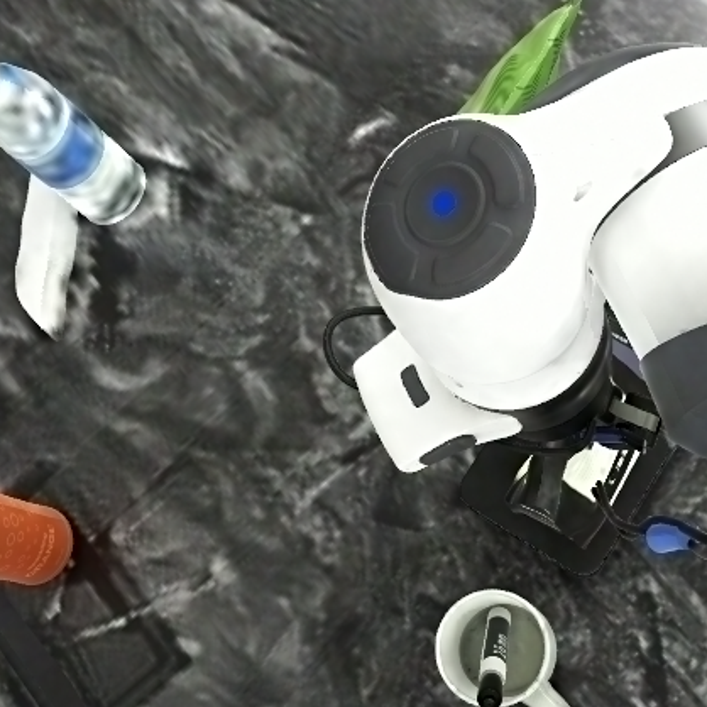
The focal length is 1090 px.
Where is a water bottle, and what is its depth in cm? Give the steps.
Pixel: (88, 153)
Endpoints: (33, 174), (84, 113)
Span in the image = √((84 − 33)² + (174 − 113)²) = 80 px
Physical span ≈ 6.6 cm
Depth = focal length × physical span ÷ span in the image = 1090 × 6.6 ÷ 80 = 89.9 cm
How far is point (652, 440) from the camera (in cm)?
62.7
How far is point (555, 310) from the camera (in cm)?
42.8
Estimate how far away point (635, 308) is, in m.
0.428
